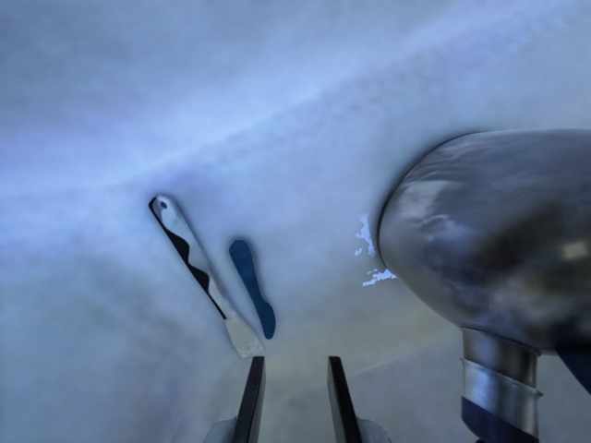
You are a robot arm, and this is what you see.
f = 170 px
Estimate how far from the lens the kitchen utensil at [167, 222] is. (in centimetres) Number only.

16.5

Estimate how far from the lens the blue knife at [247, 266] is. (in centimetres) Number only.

19.4

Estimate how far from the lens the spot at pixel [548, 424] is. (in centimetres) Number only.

21.4

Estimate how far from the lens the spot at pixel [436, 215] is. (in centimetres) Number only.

13.6

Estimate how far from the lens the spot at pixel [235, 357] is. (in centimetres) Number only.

25.6

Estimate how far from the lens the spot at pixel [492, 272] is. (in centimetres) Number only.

10.9

